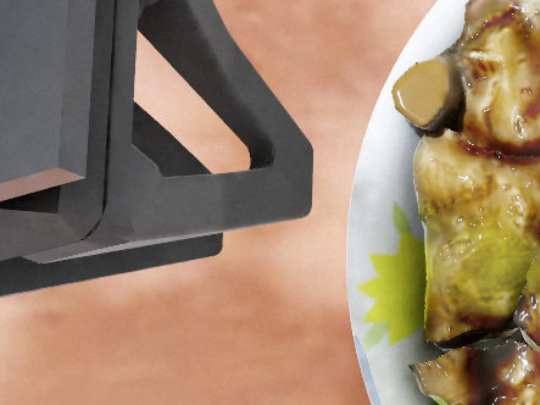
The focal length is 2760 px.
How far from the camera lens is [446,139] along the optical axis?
550 millimetres

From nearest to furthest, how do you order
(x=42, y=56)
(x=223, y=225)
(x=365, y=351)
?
(x=42, y=56) < (x=223, y=225) < (x=365, y=351)

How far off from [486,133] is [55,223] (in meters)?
0.136

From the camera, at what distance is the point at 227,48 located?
1.616 feet

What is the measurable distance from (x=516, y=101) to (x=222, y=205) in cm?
8.5

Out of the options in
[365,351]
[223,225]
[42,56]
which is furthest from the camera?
[365,351]

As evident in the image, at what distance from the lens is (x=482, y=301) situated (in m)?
0.538

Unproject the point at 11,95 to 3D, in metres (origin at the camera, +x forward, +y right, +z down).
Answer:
(0.420, -0.039, -0.016)

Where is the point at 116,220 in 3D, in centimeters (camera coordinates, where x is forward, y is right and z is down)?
(44.2, -2.5, 0.3)

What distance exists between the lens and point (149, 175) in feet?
1.487

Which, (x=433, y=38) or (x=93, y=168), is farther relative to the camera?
(x=433, y=38)

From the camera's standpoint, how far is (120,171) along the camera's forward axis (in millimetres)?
444

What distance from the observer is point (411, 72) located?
1.808ft

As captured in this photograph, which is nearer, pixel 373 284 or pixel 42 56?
pixel 42 56

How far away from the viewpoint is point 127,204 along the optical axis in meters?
0.444

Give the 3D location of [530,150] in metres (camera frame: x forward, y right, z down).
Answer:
(0.541, 0.051, -0.010)

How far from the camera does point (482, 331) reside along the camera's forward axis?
0.545 metres

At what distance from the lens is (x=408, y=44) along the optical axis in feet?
1.821

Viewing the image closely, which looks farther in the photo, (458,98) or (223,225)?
(458,98)

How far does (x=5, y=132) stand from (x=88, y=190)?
0.025m

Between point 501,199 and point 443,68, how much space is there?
2.9 cm

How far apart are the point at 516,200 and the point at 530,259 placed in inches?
0.47
